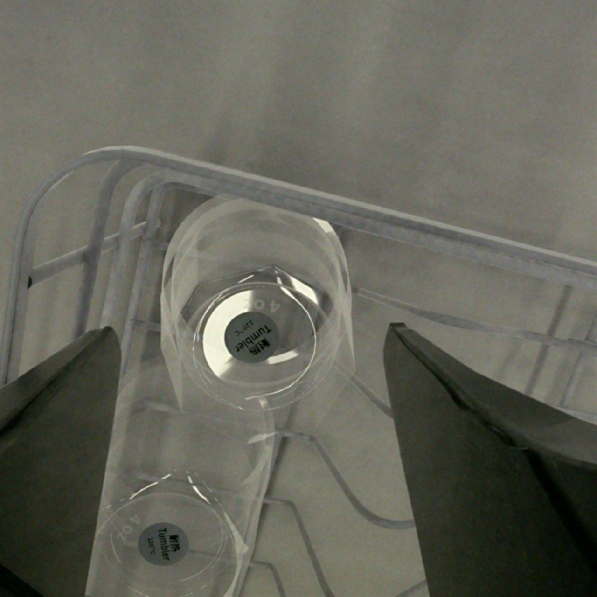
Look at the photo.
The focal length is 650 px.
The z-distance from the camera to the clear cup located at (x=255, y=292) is 0.160 meters.
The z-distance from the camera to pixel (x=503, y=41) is 0.239 meters.
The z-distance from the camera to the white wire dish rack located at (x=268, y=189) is 0.127 meters.
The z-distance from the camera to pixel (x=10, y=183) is 0.234 meters.
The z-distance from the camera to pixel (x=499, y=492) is 0.088 meters.
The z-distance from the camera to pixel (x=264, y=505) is 0.287 meters.
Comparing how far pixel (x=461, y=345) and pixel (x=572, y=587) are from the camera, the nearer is pixel (x=572, y=587).
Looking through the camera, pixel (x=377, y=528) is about 0.297 meters away.
